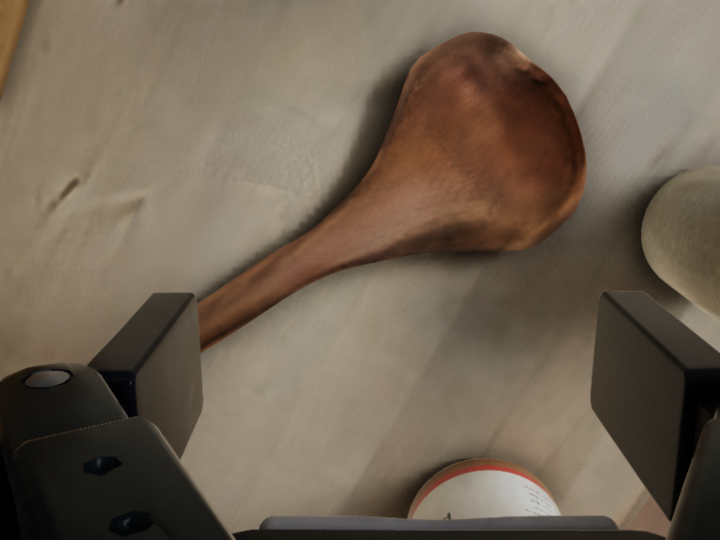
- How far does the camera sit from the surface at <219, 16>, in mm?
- about 257 millimeters
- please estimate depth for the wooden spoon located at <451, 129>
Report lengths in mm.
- about 255 millimeters
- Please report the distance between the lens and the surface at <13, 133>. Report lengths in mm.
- about 267 millimeters
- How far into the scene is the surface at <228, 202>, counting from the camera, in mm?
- about 269 millimeters
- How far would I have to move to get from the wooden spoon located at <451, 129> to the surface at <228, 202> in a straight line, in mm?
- about 80 millimeters
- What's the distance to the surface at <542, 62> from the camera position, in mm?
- about 256 millimeters
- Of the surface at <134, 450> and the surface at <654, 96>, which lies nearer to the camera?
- the surface at <134, 450>
